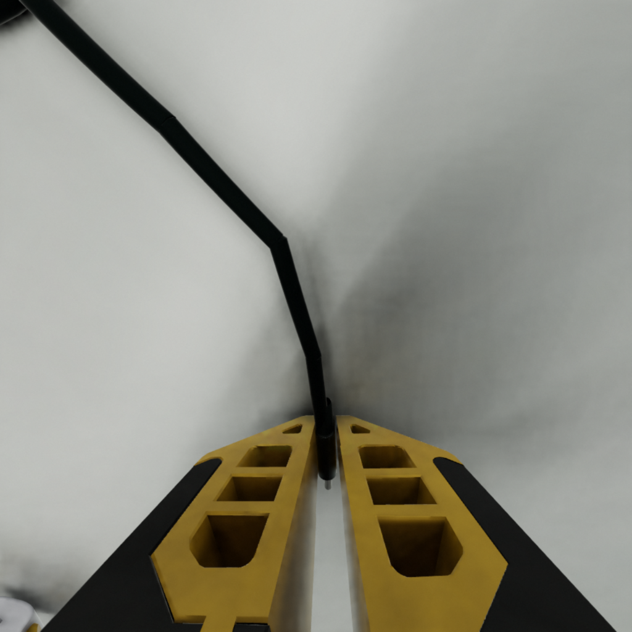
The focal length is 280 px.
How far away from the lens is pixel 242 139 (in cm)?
6.0

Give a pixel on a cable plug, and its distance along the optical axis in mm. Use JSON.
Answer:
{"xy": [322, 452], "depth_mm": 84}

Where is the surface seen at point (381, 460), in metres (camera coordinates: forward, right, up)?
(0.070, 0.017, -0.037)

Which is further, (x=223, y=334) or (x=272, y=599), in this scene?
(x=223, y=334)

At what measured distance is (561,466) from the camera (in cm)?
9.2

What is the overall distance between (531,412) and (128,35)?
0.136 m

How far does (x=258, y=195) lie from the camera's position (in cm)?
6.5

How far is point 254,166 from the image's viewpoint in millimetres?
62

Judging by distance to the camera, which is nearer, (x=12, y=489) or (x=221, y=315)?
(x=221, y=315)

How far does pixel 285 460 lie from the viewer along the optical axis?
2.86 inches

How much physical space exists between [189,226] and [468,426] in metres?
0.101

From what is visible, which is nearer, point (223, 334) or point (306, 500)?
point (306, 500)

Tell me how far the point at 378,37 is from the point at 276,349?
0.073 m

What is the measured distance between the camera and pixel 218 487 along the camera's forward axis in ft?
0.178

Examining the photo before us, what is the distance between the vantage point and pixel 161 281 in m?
0.078

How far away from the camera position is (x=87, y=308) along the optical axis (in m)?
0.085

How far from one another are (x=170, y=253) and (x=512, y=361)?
3.87 inches

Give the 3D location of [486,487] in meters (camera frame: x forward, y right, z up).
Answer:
(0.100, 0.062, -0.062)
